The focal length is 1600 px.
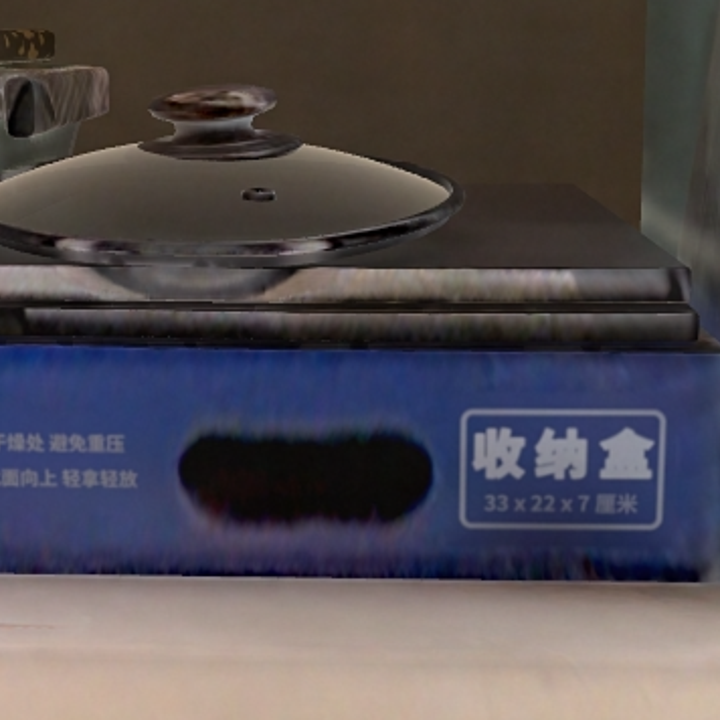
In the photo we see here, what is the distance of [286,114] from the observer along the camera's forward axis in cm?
81.2

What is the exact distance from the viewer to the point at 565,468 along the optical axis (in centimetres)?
43.4

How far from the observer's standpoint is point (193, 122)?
47.9 cm

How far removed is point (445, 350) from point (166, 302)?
0.267 ft

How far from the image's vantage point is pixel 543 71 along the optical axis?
0.805 meters

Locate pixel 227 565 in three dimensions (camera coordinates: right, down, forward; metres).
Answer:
(-0.037, 0.057, 0.443)

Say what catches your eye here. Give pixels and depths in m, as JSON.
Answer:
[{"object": "plastic storage box lid", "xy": [23, 90], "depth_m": 0.490}, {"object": "glass pot lid", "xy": [215, 168], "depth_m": 0.462}]

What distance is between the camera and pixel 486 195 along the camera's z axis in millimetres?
653

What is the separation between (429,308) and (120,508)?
102mm

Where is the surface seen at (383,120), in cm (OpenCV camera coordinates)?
(1.2, -12.2, 81.2)

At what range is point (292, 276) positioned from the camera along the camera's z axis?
0.436 meters

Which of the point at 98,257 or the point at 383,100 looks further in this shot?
the point at 383,100

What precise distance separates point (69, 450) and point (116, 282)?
4.8 centimetres

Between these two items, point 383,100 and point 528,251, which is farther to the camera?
point 383,100

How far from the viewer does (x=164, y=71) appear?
80.9cm

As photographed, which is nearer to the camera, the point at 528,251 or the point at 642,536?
the point at 642,536

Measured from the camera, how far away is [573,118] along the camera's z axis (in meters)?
0.809

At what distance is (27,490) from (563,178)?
442 millimetres
